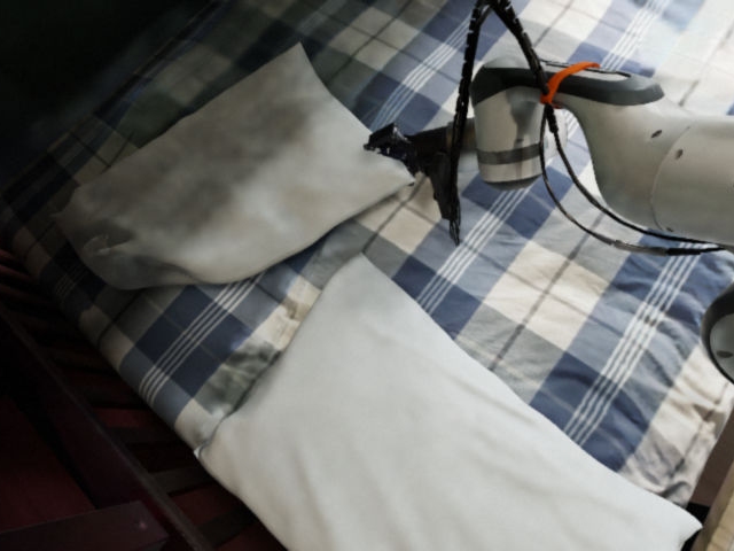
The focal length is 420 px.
Distance, the white pillow seen at column 213, row 204 to point column 255, row 218?
3.3 inches
how far between point column 384, row 161 and point column 219, row 476
22.6 inches
Estimate the camera's range to point column 276, row 472.
23.0 inches
In the actual world, point column 593, row 437 is how far from point column 276, row 472?
19.4 inches
Can you see whether point column 219, row 510 or the white pillow seen at column 213, row 204 is farther from the camera?
point column 219, row 510
i need the depth for point column 593, row 437
26.3 inches
How far from the camera would you say point column 282, row 132 is?
30.6 inches
How far away does point column 219, row 476 sit from the point where this was shot?
25.0 inches
